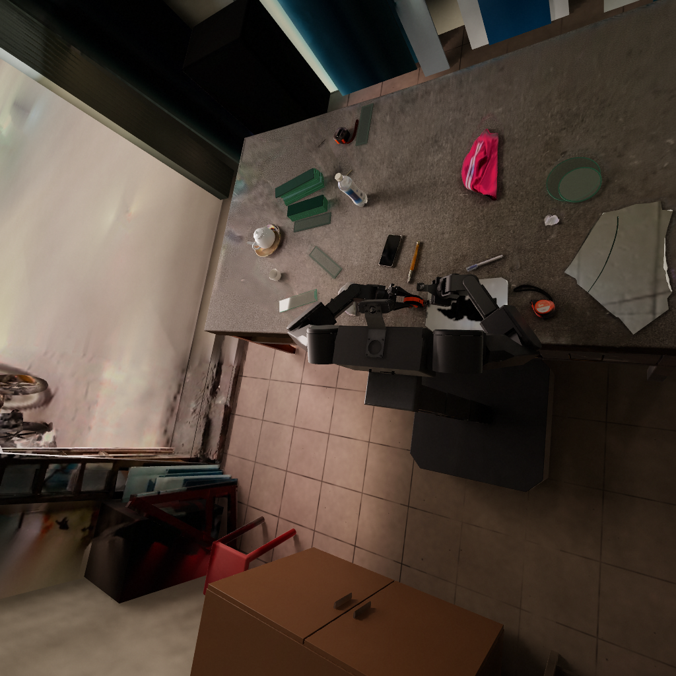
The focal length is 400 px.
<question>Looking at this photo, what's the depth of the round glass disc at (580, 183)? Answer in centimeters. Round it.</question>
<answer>139 cm</answer>
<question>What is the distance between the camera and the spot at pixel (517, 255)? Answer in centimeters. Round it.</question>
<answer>146 cm</answer>
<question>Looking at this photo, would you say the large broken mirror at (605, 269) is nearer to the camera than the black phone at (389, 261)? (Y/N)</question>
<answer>Y</answer>
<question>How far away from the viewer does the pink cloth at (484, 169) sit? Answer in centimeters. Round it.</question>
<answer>159 cm</answer>
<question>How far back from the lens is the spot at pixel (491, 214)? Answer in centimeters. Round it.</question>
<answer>155 cm</answer>
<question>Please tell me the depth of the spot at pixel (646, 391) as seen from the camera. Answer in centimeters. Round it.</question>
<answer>178 cm</answer>
